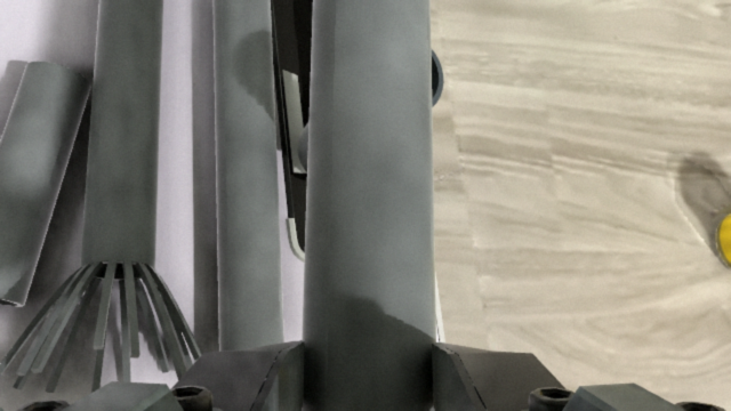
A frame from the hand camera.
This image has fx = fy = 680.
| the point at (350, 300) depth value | 12 cm |
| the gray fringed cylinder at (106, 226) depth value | 20 cm |
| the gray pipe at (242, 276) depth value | 22 cm |
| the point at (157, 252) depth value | 24 cm |
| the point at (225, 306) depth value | 23 cm |
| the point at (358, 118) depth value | 13 cm |
